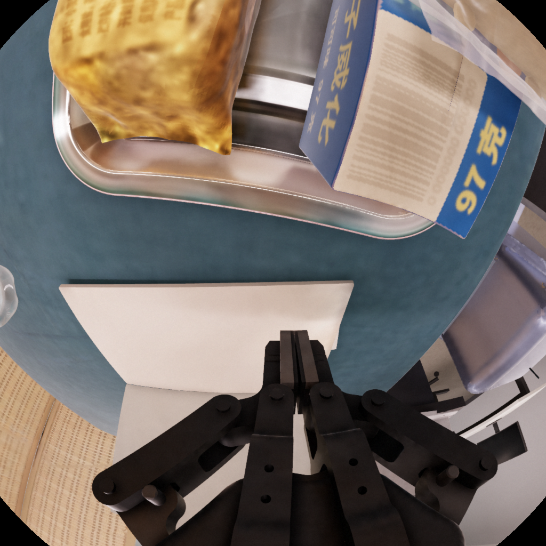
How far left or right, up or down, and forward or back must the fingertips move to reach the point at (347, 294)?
3.5 centimetres right, then 1.6 centimetres up, then 3.2 centimetres forward.
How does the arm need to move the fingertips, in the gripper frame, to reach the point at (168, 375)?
10.9 centimetres left, then 8.4 centimetres down, then 5.6 centimetres forward.
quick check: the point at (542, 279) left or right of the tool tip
Right.
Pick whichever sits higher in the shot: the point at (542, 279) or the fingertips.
The point at (542, 279).
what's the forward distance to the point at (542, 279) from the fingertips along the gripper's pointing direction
8.7 centimetres.
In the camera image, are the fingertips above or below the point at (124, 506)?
Above.
